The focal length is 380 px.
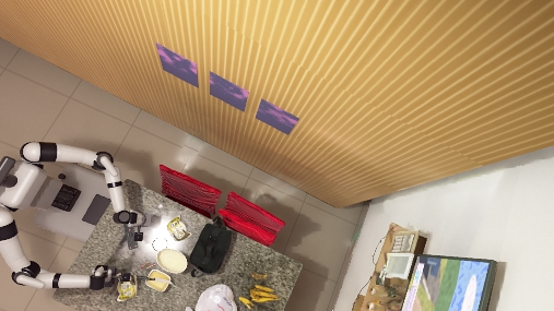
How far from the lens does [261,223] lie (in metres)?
2.340

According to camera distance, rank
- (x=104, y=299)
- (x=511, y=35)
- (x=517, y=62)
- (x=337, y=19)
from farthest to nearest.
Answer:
(x=104, y=299)
(x=337, y=19)
(x=517, y=62)
(x=511, y=35)

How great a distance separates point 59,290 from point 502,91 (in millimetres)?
2273

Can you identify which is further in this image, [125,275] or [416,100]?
[125,275]

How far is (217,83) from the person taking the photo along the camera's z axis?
6.134 feet

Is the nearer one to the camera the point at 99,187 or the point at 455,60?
the point at 455,60

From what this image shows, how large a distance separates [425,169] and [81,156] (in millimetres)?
1565

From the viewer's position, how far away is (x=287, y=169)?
273.1 centimetres

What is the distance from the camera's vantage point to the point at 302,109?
170.8 centimetres

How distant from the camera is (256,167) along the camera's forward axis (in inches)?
124.29

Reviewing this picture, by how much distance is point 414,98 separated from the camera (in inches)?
48.45

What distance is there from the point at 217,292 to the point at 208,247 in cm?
26.0

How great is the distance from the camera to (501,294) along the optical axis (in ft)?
4.562

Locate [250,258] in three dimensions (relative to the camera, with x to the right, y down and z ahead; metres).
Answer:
(-0.156, 0.622, 2.286)

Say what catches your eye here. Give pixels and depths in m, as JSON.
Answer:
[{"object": "black lunch bag", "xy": [212, 255], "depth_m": 2.133}, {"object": "white plastic shopping bag", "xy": [220, 302], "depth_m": 2.076}, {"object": "yellow game controller", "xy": [173, 226], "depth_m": 2.206}]

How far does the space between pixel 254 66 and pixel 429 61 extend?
2.411 ft

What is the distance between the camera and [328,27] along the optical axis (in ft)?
3.660

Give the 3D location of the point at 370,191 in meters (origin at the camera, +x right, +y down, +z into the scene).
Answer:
(0.591, 0.226, 2.322)
